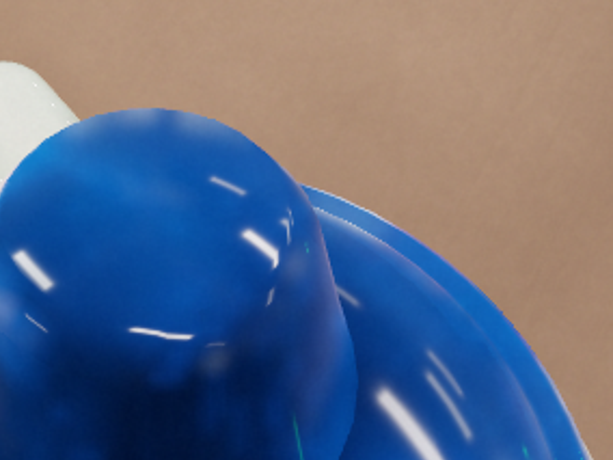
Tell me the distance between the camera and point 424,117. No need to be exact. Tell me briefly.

Around 0.57 m.

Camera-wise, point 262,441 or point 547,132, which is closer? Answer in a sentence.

Point 262,441 is closer.

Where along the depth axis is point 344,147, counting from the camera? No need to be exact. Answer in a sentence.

Its depth is about 0.56 m.

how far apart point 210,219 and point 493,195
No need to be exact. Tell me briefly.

Somewhere around 0.47 m.

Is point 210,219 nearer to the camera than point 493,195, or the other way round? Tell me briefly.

point 210,219

